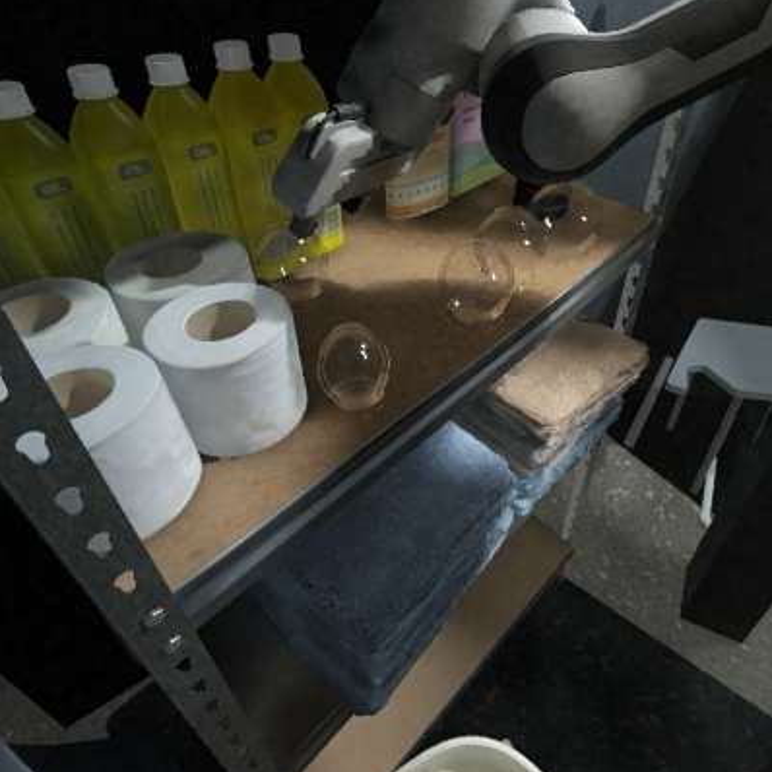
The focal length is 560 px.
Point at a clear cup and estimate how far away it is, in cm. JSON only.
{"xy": [462, 272], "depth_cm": 52.7}
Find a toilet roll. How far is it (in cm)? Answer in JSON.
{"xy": [241, 402], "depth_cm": 40.6}
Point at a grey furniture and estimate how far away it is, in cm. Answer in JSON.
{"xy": [745, 365], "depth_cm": 141.2}
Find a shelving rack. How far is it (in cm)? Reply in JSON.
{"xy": [225, 695], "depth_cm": 44.4}
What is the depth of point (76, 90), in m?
0.44
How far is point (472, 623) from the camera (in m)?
1.15
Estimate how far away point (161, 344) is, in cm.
39.4
